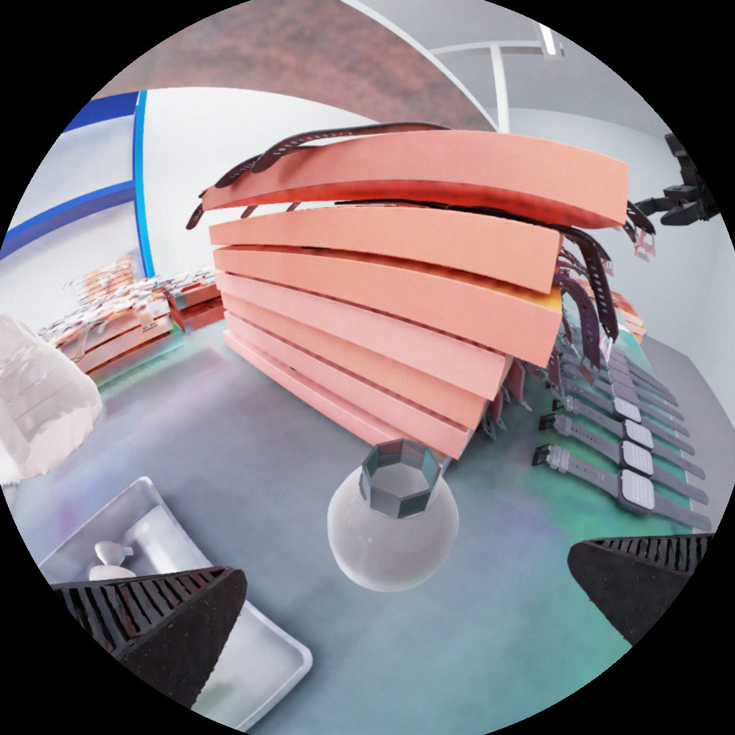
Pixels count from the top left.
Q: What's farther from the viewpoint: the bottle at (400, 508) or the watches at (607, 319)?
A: watches
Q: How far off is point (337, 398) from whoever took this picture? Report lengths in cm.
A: 22.0
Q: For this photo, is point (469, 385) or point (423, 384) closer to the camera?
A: point (469, 385)
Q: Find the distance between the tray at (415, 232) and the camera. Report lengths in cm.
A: 10.7
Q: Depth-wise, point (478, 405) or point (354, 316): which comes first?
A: point (478, 405)
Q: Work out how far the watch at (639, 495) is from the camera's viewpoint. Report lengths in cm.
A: 11.2
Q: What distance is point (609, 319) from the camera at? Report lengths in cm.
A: 10.0
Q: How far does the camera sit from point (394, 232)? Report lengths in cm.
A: 11.4
